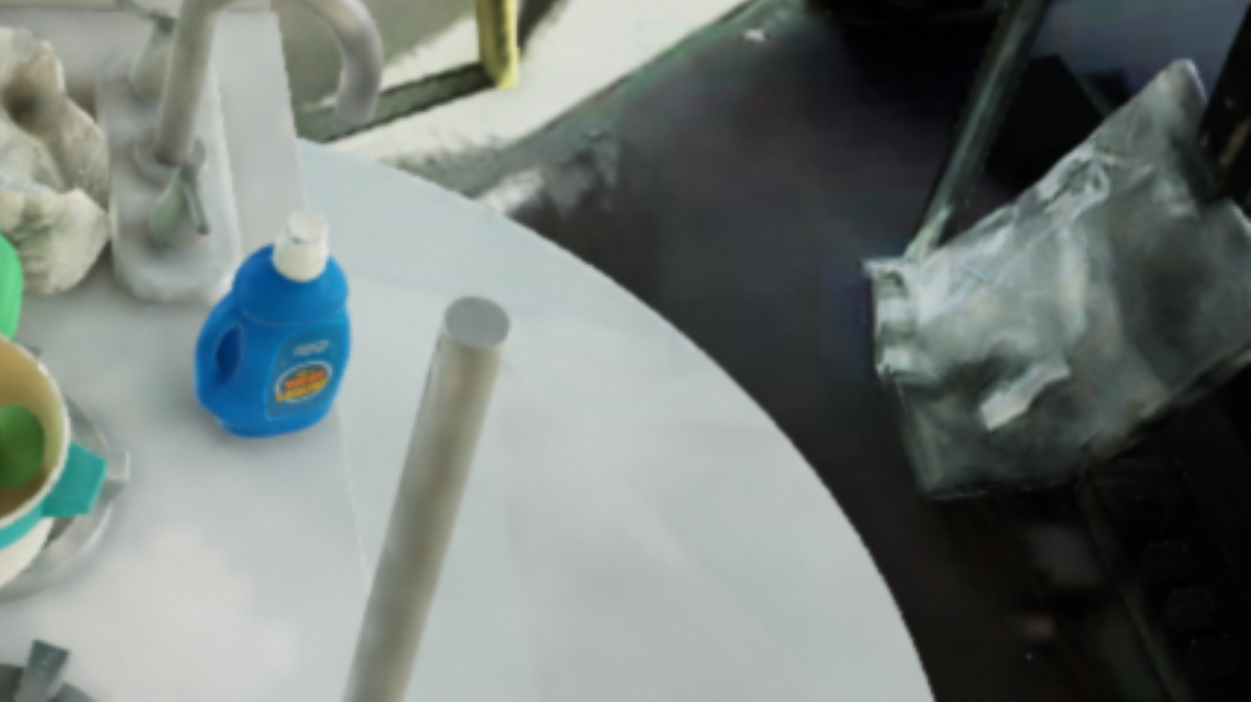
the blue bottle, width
~0.2ft

How far into the scene is the blue bottle, counting from the camera?
~5.6ft

